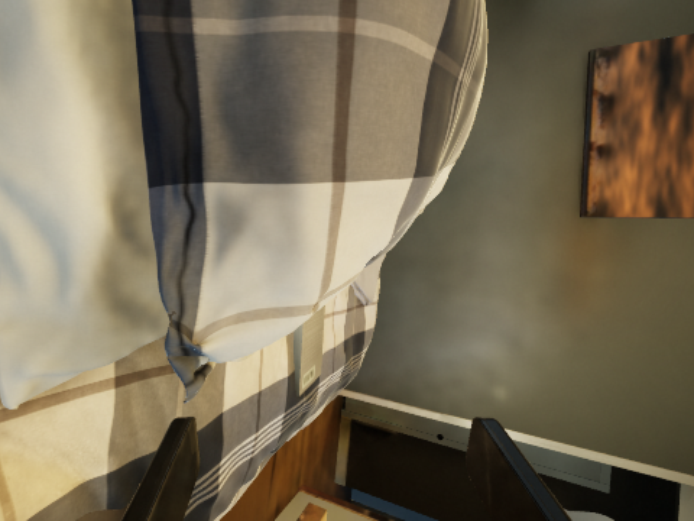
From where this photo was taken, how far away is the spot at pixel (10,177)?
14.3 cm
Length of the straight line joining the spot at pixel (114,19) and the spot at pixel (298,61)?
9.8 cm
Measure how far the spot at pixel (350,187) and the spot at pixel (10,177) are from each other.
17.4 cm
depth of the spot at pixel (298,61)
15.5 cm
